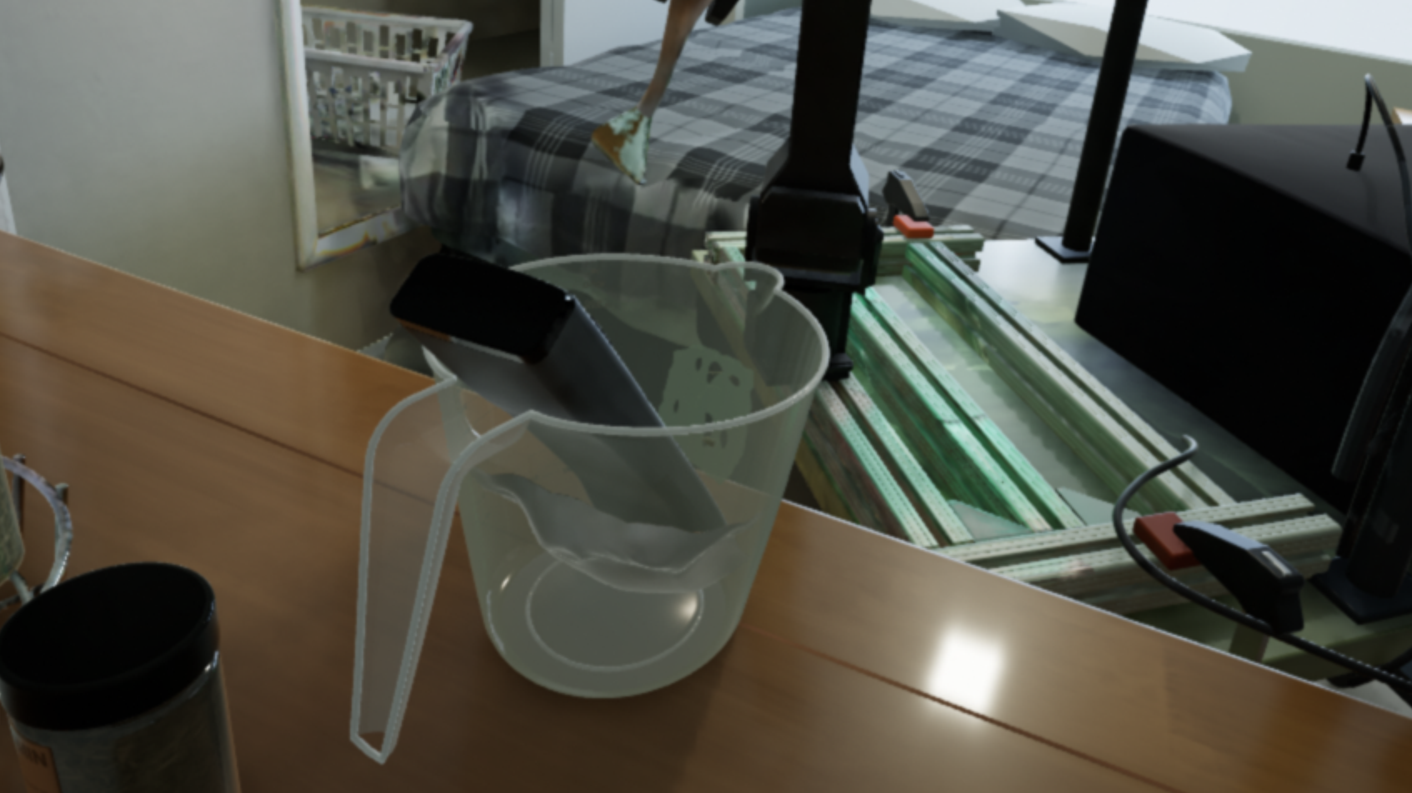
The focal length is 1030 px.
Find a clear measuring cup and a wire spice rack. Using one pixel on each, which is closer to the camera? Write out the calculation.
Clear measuring cup: at (734, 387), depth: about 41.9 cm
Wire spice rack: at (59, 568), depth: about 32.0 cm
Compare the depths: 32.0 < 41.9
Answer: wire spice rack
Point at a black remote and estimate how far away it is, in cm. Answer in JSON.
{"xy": [559, 365], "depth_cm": 27.5}
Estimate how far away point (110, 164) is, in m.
1.525
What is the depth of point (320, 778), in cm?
31.7
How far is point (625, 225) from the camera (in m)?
1.710
